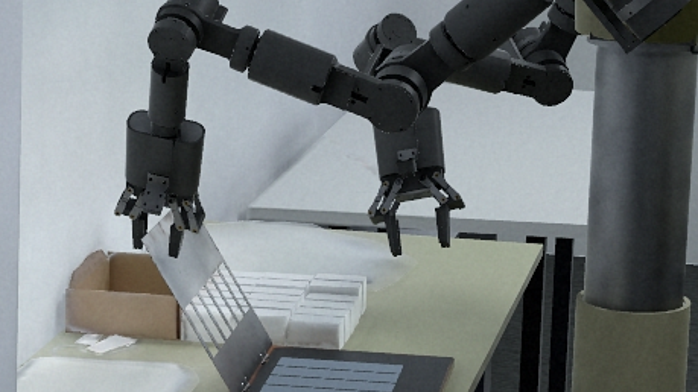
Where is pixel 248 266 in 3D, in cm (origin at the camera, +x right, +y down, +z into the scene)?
(-16.0, 11.3, 408.2)

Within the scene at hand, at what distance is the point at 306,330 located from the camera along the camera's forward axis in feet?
11.928

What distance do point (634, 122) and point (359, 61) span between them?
54.3 cm

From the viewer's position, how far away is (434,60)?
3123 mm

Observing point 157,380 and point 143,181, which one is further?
point 157,380

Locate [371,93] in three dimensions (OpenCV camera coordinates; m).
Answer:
(0.028, -0.124, 3.095)

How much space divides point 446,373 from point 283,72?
611 mm

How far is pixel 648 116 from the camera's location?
11.076 ft

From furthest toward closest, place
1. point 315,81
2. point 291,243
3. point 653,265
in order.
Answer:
point 291,243 > point 653,265 > point 315,81

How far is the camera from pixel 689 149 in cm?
342.3

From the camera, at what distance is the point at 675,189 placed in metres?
3.412

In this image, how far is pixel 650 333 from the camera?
3.430 metres

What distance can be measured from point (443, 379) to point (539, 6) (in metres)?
0.645

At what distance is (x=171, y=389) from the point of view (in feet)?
11.184

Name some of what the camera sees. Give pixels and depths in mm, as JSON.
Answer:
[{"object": "hinged fixture", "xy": [426, 382], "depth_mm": 3453}, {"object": "white plastic sheet", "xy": [166, 391], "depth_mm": 3400}]

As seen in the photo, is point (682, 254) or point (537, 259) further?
point (537, 259)

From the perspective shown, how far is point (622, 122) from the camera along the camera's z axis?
3387 mm

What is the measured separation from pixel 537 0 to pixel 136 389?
79.0 centimetres
